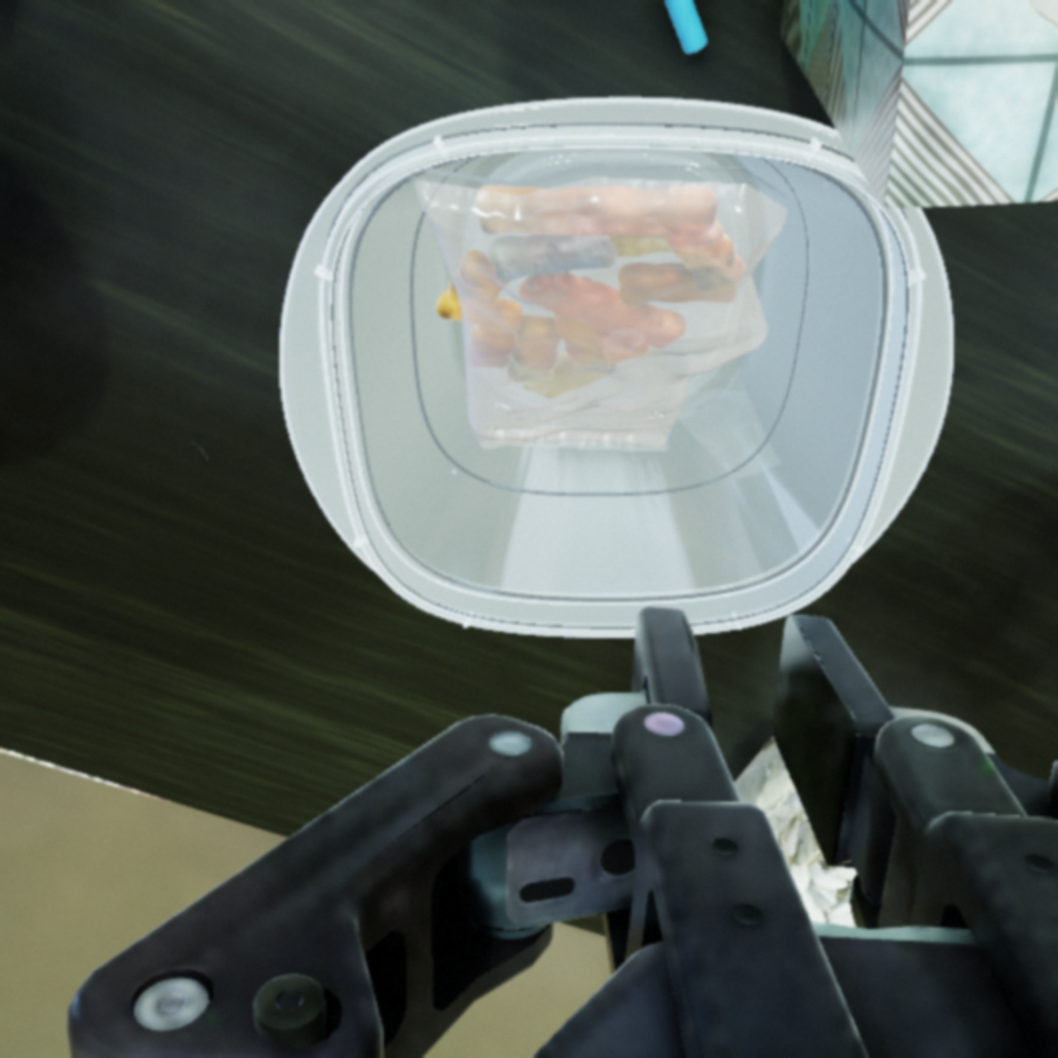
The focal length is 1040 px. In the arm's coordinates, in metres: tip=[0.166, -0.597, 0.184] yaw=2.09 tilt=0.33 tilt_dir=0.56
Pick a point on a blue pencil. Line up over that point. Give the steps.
Blue pencil: at (681, 23)
Going straight down, the gripper lands at: (659, 317)
Error right in the image ≈ 0.006 m
Error up in the image ≈ 0.057 m
Image right, in the arm's axes = (cos(yaw), sin(yaw)) = (cos(2.09), sin(2.09)) = (-0.496, 0.868)
Image up, in the arm's axes = (-sin(yaw), cos(yaw)) = (-0.868, -0.496)
Move = error right × image right + error up × image up = 0.006 × (-0.496, 0.868) + 0.057 × (-0.868, -0.496) = (-0.052, -0.023) m
Goal = tip + move = (0.166, -0.597) + (-0.052, -0.023) = (0.114, -0.620) m
Length of the move = √((-0.052)² + (-0.023)²) = 0.057 m
Lined up already (within 0.02 m)? 0.057 ≥ 0.02, so no
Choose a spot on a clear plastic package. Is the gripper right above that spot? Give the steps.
Clear plastic package: at (595, 329)
Going straight down, the gripper lands at: (659, 317)
Error right in the image ≈ -0.016 m
Error up in the image ≈ -0.007 m
Image right, in the arm's axes = (cos(yaw), sin(yaw)) = (cos(2.09), sin(2.09)) = (-0.496, 0.868)
Image up, in the arm's axes = (-sin(yaw), cos(yaw)) = (-0.868, -0.496)
Move = error right × image right + error up × image up = -0.016 × (-0.496, 0.868) + (-0.007) × (-0.868, -0.496) = (0.014, -0.010) m
Goal = tip + move = (0.166, -0.597) + (0.014, -0.010) = (0.180, -0.607) m
Length of the move = √(0.014² + (-0.010)²) = 0.017 m
Lined up (within 0.02 m)? 0.017 < 0.02, so yes
